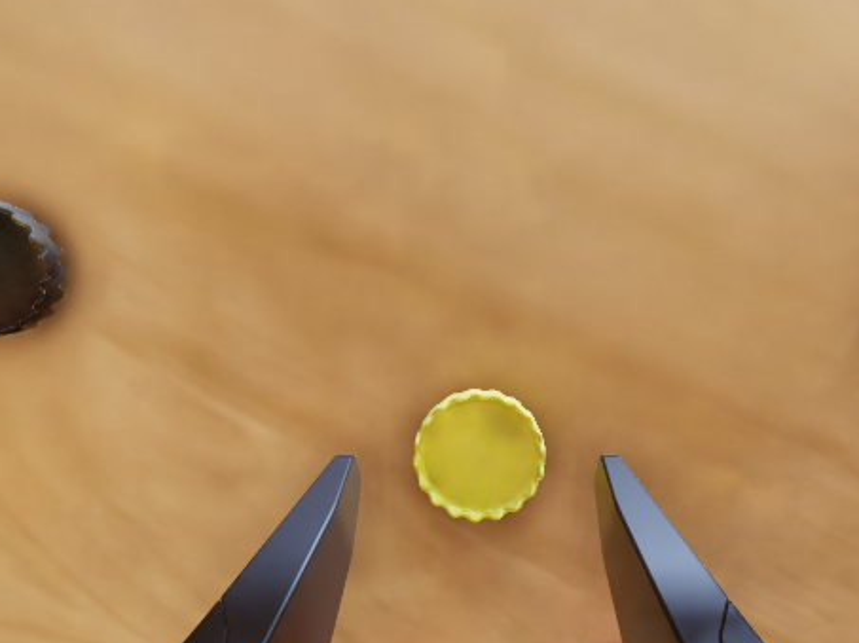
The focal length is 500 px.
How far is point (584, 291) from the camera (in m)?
0.121
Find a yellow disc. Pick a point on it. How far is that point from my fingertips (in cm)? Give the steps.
Where the fingertips would meet: pixel (477, 472), depth ≈ 11.0 cm
Yellow disc: pixel (467, 440), depth ≈ 12.2 cm
Forward = object depth − fingertip depth = 12.2 − 11.0 = 1.2 cm
Right of the fingertips ≈ -0.3 cm
Down from the fingertips ≈ -0.3 cm
Total distance = √(forward² + right² + down²) = √(1.2² + (-0.3)² + (-0.3)²) = 1.3 cm
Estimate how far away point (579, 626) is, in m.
0.133
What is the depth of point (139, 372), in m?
0.125
